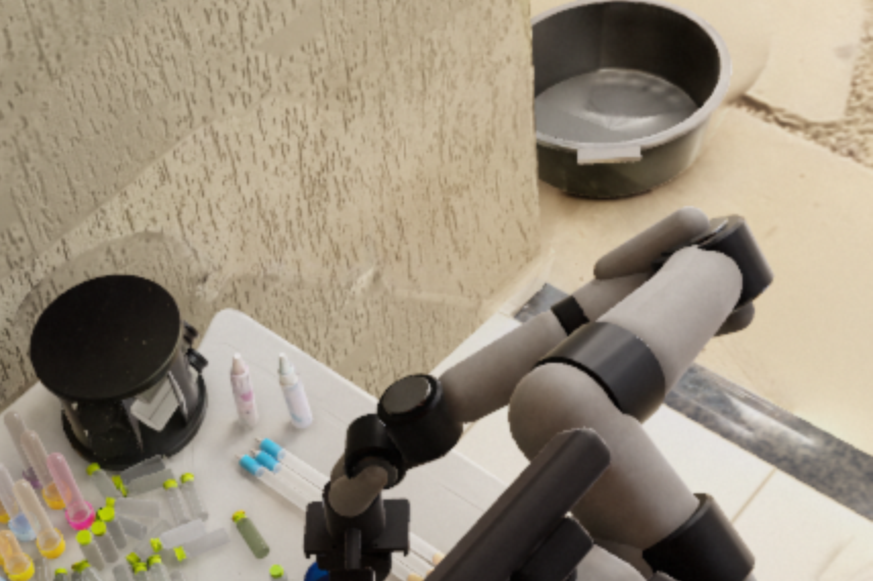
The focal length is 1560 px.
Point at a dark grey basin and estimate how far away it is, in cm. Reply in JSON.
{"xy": [596, 119], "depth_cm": 307.5}
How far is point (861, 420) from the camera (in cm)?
251.8
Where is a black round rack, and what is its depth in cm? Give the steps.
Location: (119, 333)
Opposite edges: (79, 283), (165, 460)
Apparent size = sqrt((165 - 79)^2 + (460 - 283)^2) = 197 px
Real size: about 23.5 cm
Distance = focal length * real size / apparent size = 1560 * 23.5 / 197 = 186.1 cm
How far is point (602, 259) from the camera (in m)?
1.380
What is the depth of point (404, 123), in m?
2.329
